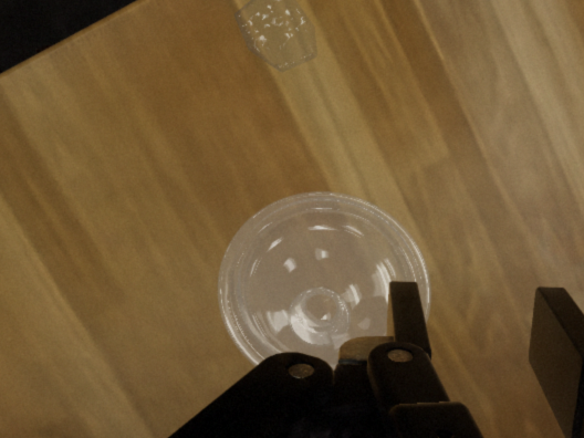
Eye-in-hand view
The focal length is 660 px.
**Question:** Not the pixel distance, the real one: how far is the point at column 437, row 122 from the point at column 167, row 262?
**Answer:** about 0.136 metres

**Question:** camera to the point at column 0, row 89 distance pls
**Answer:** about 0.292 metres

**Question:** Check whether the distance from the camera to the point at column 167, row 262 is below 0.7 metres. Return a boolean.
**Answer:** true

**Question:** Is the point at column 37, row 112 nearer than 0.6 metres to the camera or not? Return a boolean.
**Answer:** true

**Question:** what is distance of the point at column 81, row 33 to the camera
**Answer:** about 0.281 metres

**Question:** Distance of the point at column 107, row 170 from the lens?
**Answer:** about 0.297 metres

